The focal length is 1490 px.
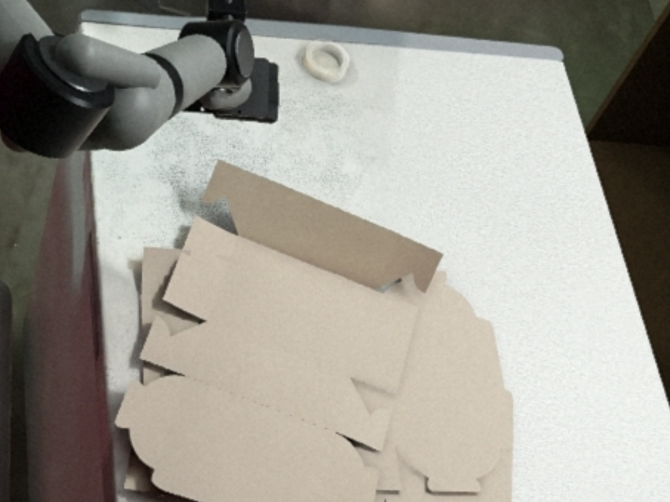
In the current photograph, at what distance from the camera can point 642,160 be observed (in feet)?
10.101

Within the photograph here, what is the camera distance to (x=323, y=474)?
164.6 centimetres

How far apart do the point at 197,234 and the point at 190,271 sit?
5.4cm

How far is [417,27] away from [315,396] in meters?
1.749

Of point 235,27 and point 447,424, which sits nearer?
point 235,27

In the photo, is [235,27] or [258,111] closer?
[235,27]

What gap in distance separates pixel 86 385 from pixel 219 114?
451mm

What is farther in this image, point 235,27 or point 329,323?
point 329,323

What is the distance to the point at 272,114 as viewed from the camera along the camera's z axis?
5.311 feet

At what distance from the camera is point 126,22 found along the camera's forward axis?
6.431 ft

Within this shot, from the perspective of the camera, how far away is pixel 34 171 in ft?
9.274

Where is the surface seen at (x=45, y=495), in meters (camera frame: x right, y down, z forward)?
(-0.430, 0.361, 2.216)

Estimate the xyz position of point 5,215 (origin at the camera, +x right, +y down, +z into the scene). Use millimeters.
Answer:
(-613, -66, 2755)

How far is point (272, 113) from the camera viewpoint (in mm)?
1619

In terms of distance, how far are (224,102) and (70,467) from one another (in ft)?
2.276

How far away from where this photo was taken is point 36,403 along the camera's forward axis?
7.714 ft

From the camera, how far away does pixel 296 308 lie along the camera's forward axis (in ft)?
5.830
